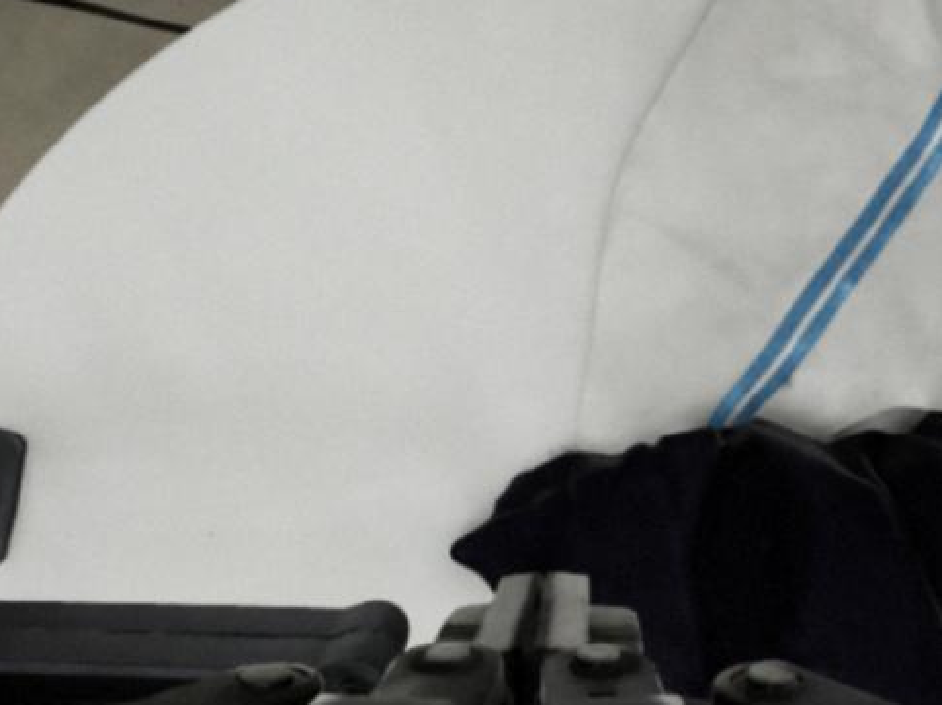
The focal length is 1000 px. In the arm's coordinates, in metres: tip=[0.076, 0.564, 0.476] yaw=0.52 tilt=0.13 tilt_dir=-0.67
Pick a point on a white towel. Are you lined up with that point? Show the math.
White towel: pixel (776, 198)
Where the gripper would land: (554, 320)
Gap right in the image: about 0.113 m
Gap up in the image: about 0.065 m
Image right, in the arm's axes = (cos(yaw), sin(yaw)) = (cos(0.52), sin(0.52)) = (0.868, 0.497)
Image up, in the arm's axes = (-sin(yaw), cos(yaw)) = (-0.497, 0.868)
Move = gap right * image right + gap up * image up = 0.113 * (0.868, 0.497) + 0.065 * (-0.497, 0.868) = (0.066, 0.113) m
New position = tip + move = (0.076, 0.564) + (0.066, 0.113) = (0.142, 0.677) m
Distance to move = sqrt(0.066^2 + 0.113^2) = 0.131 m
Lined up (within 0.02 m)? 0.131 >= 0.02, so no
